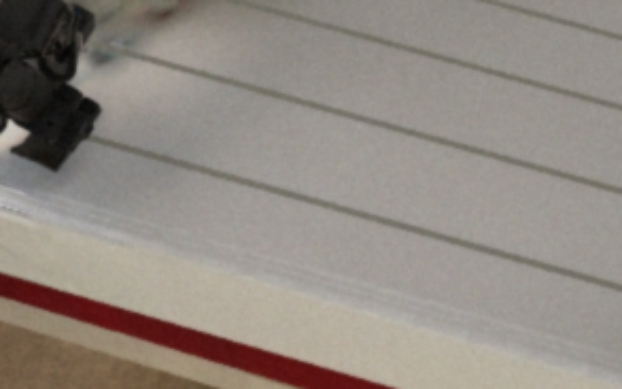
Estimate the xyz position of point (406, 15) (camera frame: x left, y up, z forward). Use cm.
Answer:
(-12.6, 23.5, 156.5)

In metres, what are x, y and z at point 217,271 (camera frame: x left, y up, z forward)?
(0.110, -0.090, 1.404)

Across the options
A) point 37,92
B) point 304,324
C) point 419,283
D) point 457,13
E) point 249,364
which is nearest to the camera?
point 37,92

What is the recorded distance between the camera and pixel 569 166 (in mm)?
1471

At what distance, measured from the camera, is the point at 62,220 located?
1415 mm

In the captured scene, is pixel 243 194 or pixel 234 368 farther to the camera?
pixel 234 368

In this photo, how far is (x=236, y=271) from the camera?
140.2cm

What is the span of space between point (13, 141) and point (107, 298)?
0.262 meters

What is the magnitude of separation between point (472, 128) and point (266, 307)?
33.9 cm

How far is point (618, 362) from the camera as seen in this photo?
1358 mm

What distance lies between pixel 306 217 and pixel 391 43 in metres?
0.285

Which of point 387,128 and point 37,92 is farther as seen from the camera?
point 387,128

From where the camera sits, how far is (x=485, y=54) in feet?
5.072

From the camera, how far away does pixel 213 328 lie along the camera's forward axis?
155.4 cm

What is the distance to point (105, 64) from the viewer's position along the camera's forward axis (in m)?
1.484

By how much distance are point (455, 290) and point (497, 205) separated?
13.0 cm

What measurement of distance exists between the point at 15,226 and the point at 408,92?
51.2cm

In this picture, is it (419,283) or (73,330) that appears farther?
(73,330)

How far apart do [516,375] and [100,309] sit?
2.793 feet

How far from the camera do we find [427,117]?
148.8cm

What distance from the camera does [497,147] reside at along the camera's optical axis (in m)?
1.476

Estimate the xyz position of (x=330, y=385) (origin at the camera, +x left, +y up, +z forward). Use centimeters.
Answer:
(-3.2, -32.4, 201.9)

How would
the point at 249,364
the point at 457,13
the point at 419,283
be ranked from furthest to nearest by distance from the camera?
the point at 249,364, the point at 457,13, the point at 419,283
